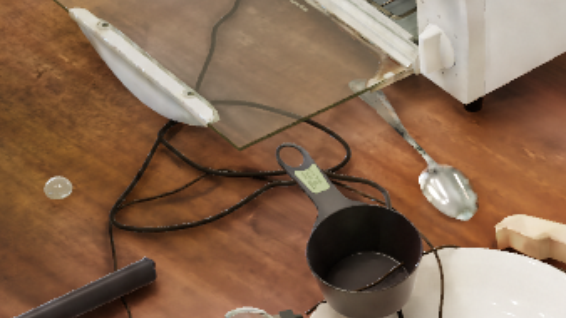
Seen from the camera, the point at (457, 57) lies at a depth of 2.2 m.
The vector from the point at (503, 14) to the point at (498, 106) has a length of 0.1 m.
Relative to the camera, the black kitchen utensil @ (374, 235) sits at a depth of 2.1 m.
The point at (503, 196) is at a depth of 2.2 m.
